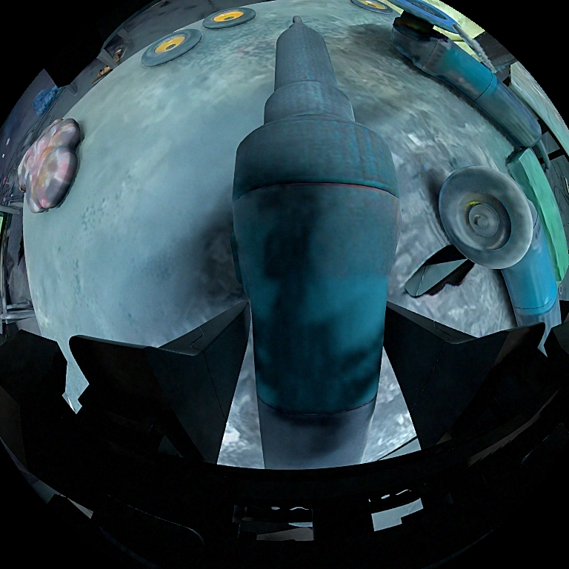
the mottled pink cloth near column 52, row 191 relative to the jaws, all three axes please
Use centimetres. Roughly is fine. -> Left: 29 cm, up: 10 cm, forward: 8 cm
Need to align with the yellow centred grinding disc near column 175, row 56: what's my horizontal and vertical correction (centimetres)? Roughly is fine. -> Left: 16 cm, up: 27 cm
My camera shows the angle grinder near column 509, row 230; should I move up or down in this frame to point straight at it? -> Up
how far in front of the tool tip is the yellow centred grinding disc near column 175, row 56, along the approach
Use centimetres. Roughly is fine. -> 16 cm
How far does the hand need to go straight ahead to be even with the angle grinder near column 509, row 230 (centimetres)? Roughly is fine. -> 2 cm
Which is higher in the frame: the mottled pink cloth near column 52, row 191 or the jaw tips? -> The mottled pink cloth near column 52, row 191
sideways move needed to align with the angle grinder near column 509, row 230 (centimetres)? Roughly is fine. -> Right: 16 cm
